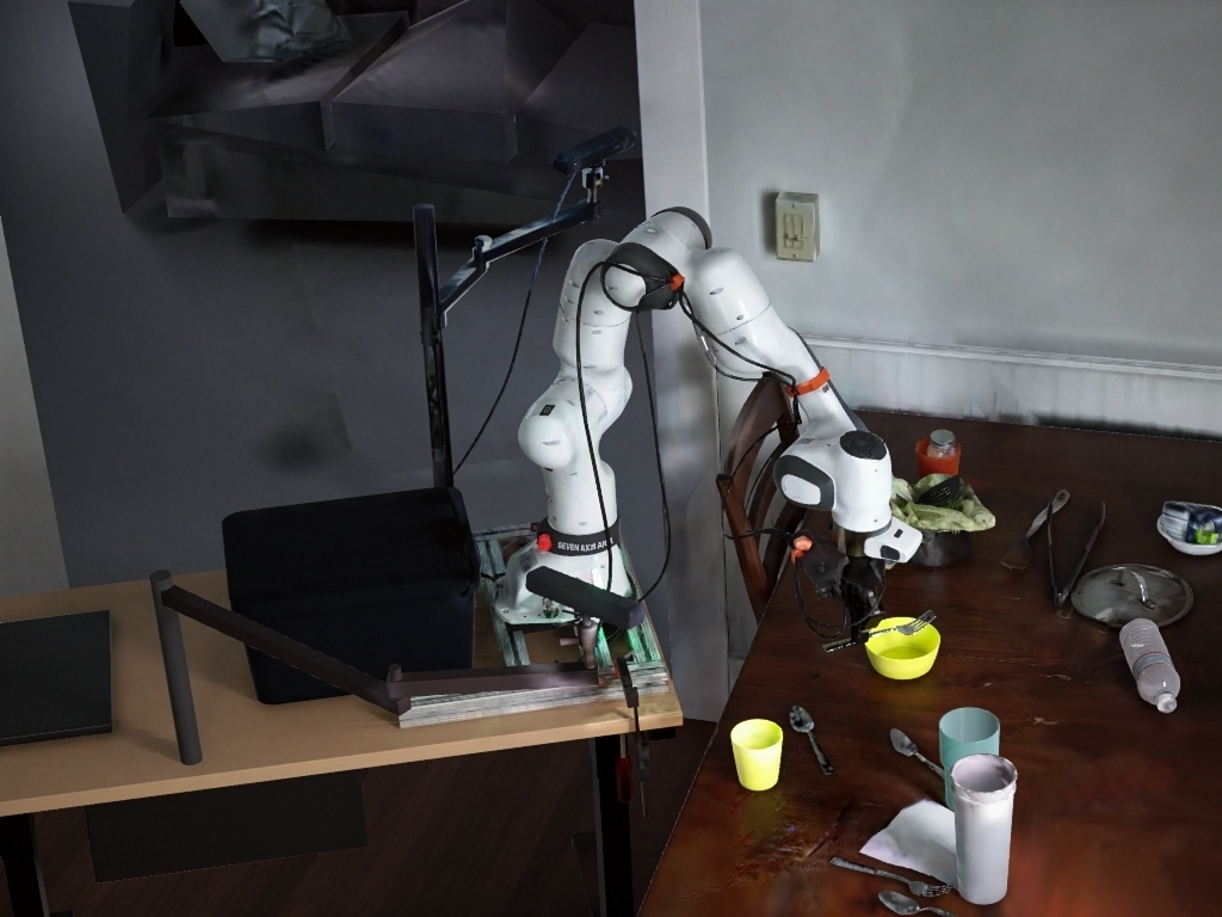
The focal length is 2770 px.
Input: How wide must the gripper open to fit around the tall cup near <983, 802>? Round it.
Output: 8 centimeters
Input: Along whichever side is longest, how long is the tall cup near <983, 802>? Round it.
Output: 21 centimeters
Input: Where along the depth axis is the tall cup near <983, 802>, counting from the camera? Round it.
Output: 374 centimeters
